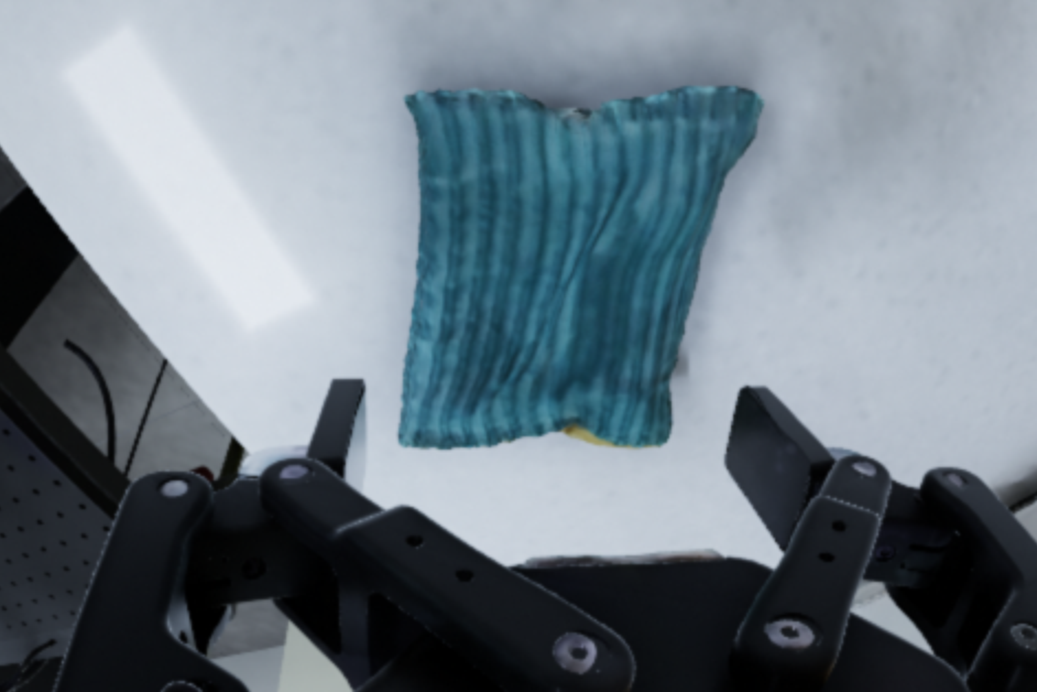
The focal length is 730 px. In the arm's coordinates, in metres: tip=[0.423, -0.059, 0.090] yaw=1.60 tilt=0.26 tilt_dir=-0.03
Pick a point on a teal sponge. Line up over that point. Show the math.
Teal sponge: pixel (509, 342)
Spot straight below the gripper: (538, 342)
Offset right in the picture ≈ -0.008 m
Offset up in the picture ≈ 0.001 m
Picture right, in the arm's axes = (cos(yaw), sin(yaw)) = (cos(1.60), sin(1.60)) = (-0.029, 1.000)
Picture up, in the arm's axes = (-sin(yaw), cos(yaw)) = (-1.000, -0.029)
Move = offset right * picture right + offset up * picture up = -0.008 * (-0.029, 1.000) + 0.001 * (-1.000, -0.029) = (-0.001, -0.008) m
Goal = tip + move = (0.423, -0.059) + (-0.001, -0.008) = (0.422, -0.067) m
Length of the move = sqrt((-0.001)^2 + (-0.008)^2) = 0.008 m
Lined up already (within 0.02 m)? 0.008 < 0.02, so yes
